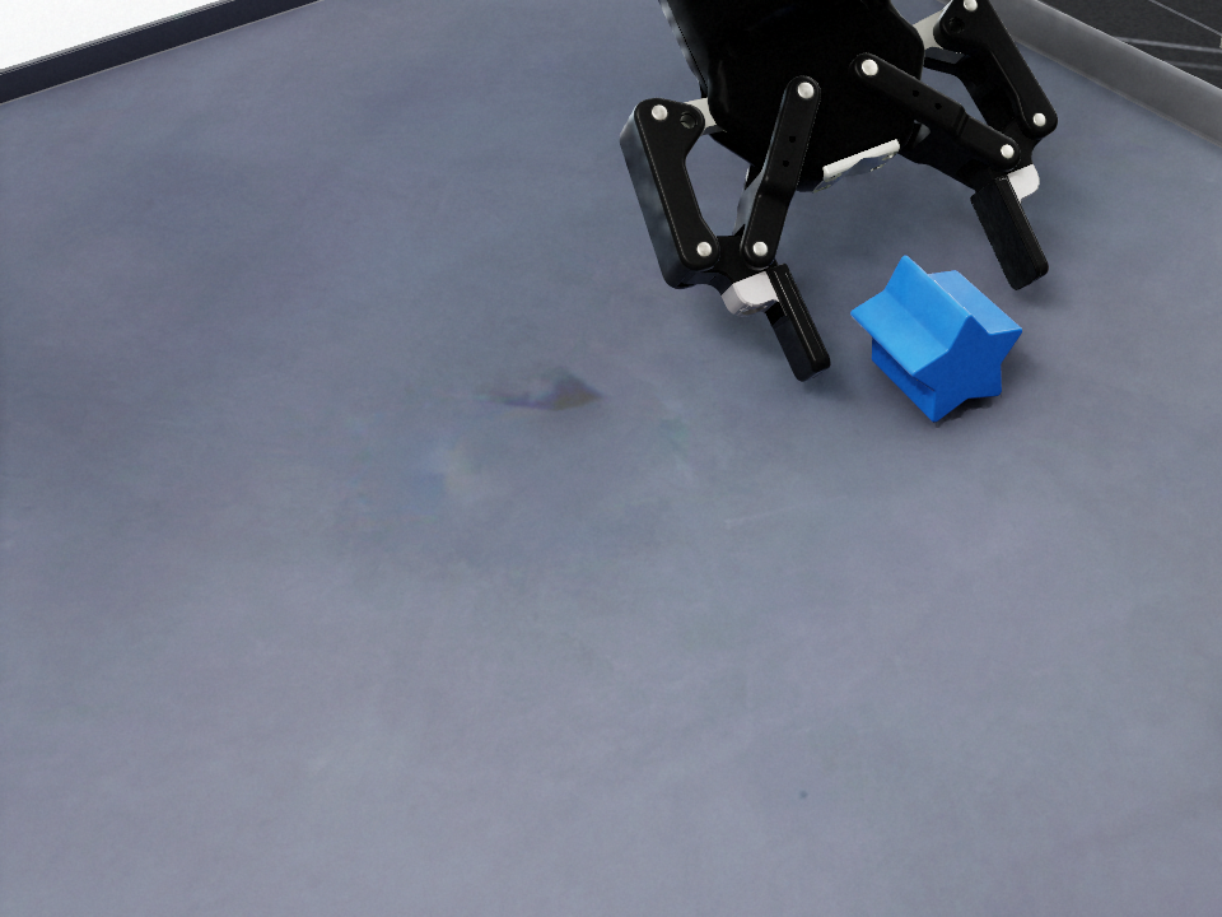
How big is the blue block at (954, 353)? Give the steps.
Real size ≈ 5.3 cm
Edge pixels: (884, 288), (999, 395)
Size in the image = √((999 − 884)² + (395 − 288)²) = 157 px
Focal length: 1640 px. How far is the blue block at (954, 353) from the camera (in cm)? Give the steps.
Distance from the camera = focal length × real size / size in the image = 1640 × 5.3 / 157 = 55.4 cm
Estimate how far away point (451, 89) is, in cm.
72.8
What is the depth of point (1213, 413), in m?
0.555
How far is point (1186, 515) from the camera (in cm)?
52.0
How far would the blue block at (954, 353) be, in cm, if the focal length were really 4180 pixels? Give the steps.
Distance from the camera = focal length × real size / size in the image = 4180 × 5.3 / 157 = 141.1 cm
